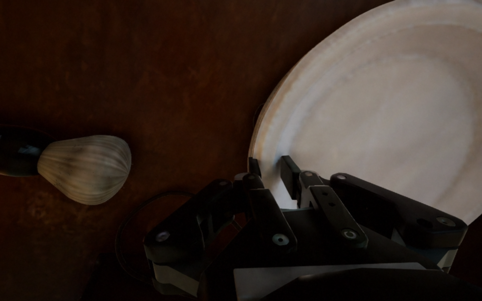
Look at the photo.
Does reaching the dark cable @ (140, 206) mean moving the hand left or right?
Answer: My answer: left.
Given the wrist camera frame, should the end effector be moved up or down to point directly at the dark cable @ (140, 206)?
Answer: Needs to go down.
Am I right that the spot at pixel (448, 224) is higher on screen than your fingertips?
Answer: No.
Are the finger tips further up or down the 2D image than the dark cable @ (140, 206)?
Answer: The finger tips are further up in the 2D image.
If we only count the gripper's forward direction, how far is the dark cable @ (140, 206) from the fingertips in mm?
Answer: 15 mm along the approach axis.
